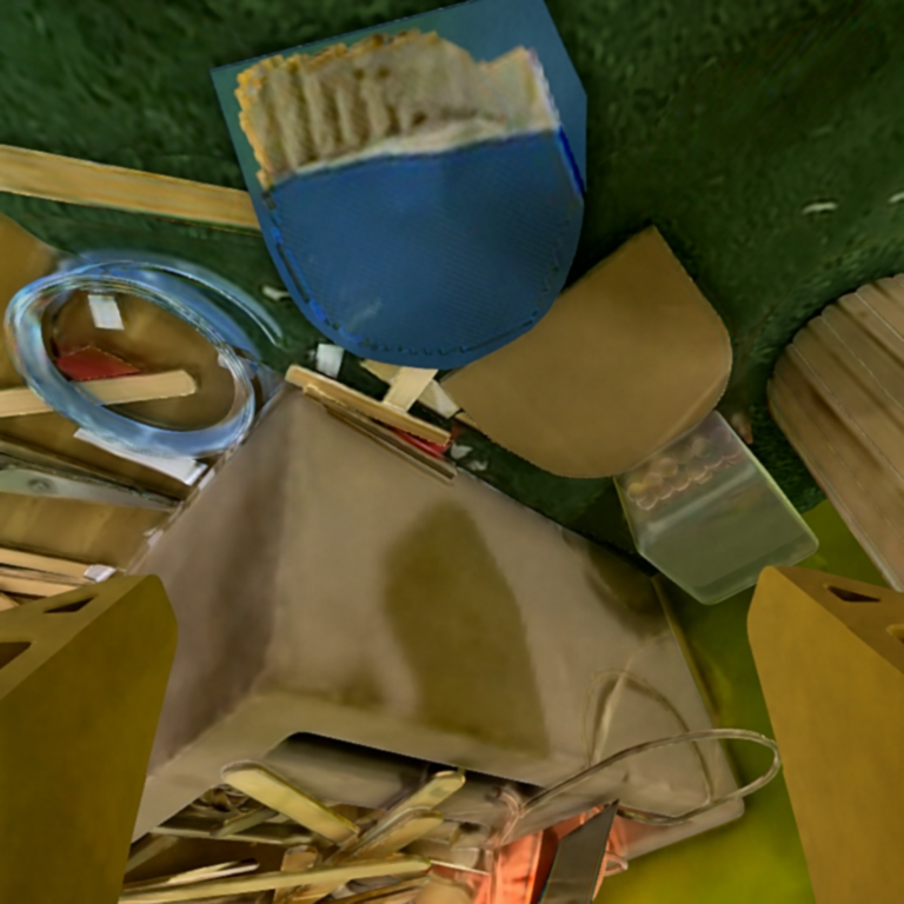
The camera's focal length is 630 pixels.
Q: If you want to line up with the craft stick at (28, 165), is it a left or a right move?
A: Left
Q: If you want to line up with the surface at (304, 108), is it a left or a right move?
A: Left
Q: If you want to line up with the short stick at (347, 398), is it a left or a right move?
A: Left
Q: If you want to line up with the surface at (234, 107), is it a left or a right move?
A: Left
